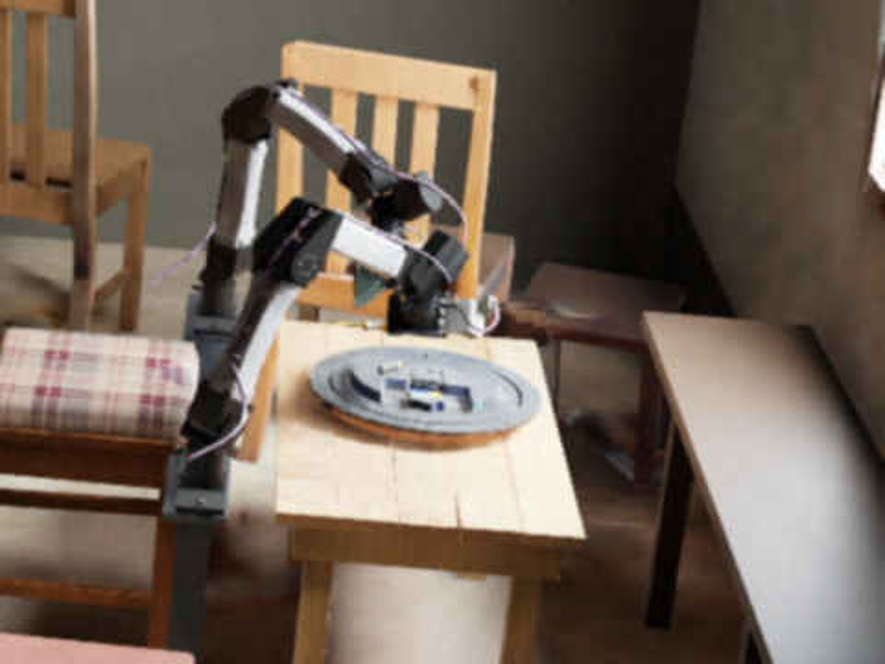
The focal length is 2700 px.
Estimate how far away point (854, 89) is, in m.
4.72
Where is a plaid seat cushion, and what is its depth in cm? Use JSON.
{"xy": [142, 395], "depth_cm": 437.1}
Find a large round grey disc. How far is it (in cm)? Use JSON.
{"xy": [485, 406], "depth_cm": 447.5}
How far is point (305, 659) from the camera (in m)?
4.22
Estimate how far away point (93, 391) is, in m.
4.37
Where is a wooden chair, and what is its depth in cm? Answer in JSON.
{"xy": [28, 157], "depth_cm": 557.8}
